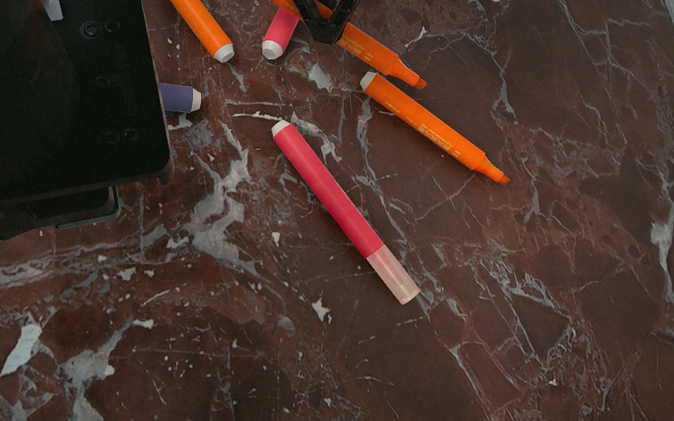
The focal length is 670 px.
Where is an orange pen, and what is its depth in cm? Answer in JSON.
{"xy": [217, 43], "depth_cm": 40.6}
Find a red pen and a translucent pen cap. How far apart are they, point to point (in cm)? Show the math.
Red pen: at (353, 224), depth ~ 40.1 cm
Translucent pen cap: at (390, 274), depth ~ 39.9 cm
Offset in the image plane ~ 3.8 cm
Depth offset = 40.1 - 39.9 = 0.2 cm
Straight-line distance = sqrt(offset in the image plane**2 + depth offset**2) = sqrt(3.8**2 + 0.2**2) = 3.8 cm
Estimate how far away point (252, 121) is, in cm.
41.4
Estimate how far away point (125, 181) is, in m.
0.203
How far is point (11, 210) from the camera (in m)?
0.201
